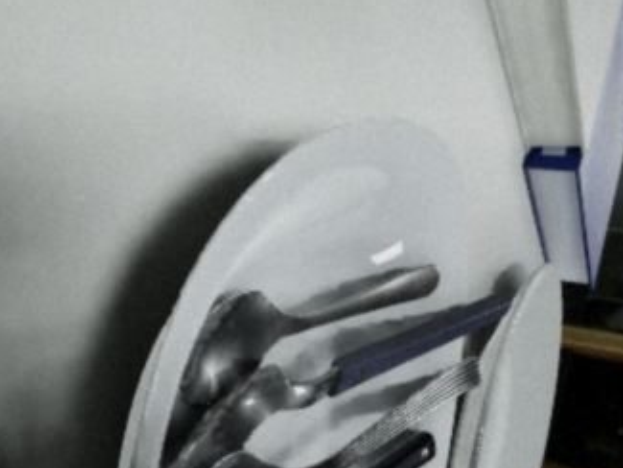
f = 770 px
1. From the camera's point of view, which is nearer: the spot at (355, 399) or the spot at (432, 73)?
the spot at (355, 399)
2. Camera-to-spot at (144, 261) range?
approx. 187mm
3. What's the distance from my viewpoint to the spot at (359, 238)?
approx. 268mm
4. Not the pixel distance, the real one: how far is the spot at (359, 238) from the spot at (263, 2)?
approx. 86mm
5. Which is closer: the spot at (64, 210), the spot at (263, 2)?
the spot at (64, 210)
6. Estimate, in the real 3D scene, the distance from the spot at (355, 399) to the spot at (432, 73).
approx. 151mm
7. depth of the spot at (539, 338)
approx. 620mm
